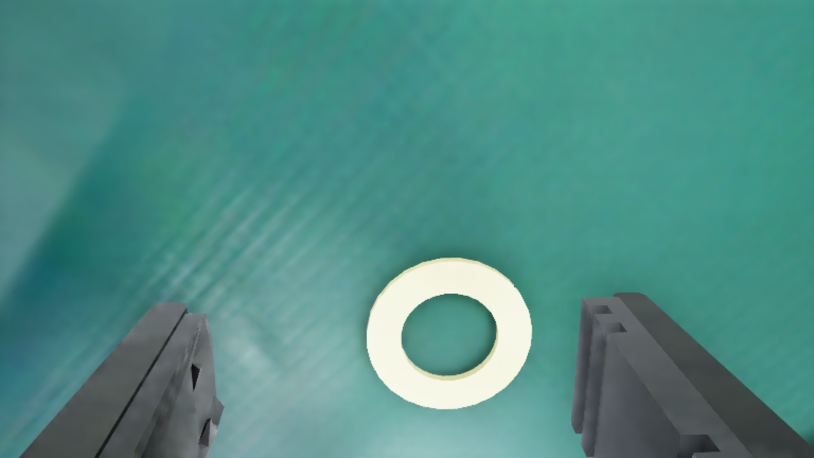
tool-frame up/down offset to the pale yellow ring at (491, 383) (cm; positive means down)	+1.4
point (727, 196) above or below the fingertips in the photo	above
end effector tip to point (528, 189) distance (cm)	3.1
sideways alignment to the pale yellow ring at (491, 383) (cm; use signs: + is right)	+1.4
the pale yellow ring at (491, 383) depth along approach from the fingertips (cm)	1.9
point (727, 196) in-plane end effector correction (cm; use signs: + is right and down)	(+4.6, -1.3)
